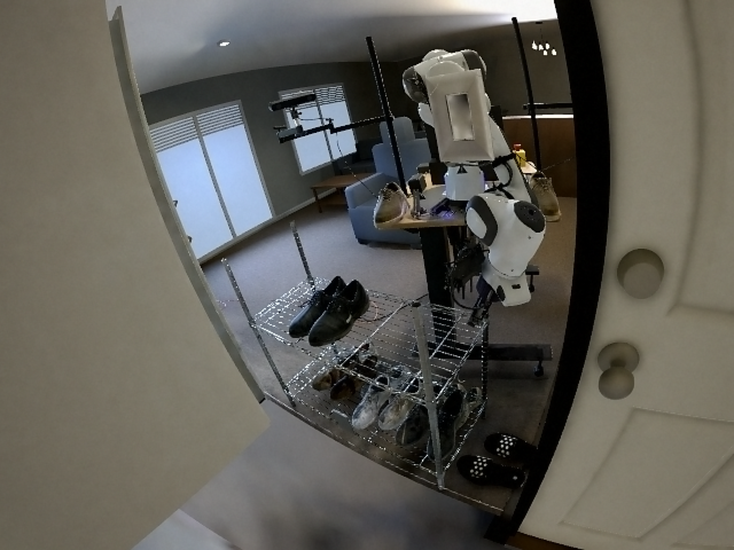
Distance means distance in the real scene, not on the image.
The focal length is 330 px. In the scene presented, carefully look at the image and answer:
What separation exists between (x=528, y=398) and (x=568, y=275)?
1162 mm

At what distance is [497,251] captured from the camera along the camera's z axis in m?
0.61

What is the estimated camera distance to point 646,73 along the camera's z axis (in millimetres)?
191

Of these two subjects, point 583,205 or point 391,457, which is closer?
point 583,205

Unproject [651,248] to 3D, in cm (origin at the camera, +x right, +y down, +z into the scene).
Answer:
(32.1, -3.0, 27.1)

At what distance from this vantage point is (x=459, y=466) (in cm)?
111.4

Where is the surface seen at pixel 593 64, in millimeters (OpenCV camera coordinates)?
(213, -198, 212)

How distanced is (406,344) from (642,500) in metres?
1.52

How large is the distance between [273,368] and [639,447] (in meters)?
1.46

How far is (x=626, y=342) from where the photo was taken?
1.110 feet

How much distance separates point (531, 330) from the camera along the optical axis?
5.611 ft

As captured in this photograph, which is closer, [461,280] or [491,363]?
[461,280]

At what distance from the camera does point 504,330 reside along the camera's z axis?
1777 millimetres

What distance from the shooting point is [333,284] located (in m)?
1.32

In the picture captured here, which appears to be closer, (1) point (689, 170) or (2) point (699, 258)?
(1) point (689, 170)

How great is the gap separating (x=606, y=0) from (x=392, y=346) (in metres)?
1.86

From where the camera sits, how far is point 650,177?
0.24m
